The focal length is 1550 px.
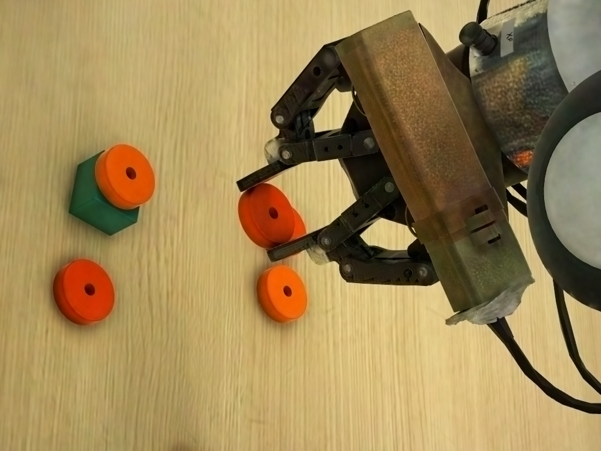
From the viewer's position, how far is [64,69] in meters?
0.918

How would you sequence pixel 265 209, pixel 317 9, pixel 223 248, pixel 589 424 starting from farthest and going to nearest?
pixel 589 424 > pixel 317 9 > pixel 223 248 > pixel 265 209

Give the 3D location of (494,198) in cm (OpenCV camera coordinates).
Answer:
(8.8, -1.2, 70.3)

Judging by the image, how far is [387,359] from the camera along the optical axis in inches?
41.22

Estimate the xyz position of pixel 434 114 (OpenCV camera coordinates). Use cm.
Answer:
(6.0, -5.0, 69.8)

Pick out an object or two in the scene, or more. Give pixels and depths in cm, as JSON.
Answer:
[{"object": "green cube", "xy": [110, 218], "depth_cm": 88.2}, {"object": "red-orange disc", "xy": [258, 217], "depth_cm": 85.9}]

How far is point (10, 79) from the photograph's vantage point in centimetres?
88.4

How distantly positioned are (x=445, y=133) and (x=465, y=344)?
442 millimetres

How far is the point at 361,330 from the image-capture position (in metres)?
1.037

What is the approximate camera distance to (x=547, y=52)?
70.4 centimetres

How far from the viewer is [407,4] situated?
1213 mm

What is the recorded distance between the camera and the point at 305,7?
111.4 centimetres

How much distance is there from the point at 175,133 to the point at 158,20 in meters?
0.078

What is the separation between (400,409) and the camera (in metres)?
1.039

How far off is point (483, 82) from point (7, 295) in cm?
28.4

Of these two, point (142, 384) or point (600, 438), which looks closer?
point (142, 384)

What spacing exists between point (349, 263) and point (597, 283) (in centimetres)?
25.3

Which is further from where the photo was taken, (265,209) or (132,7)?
(132,7)
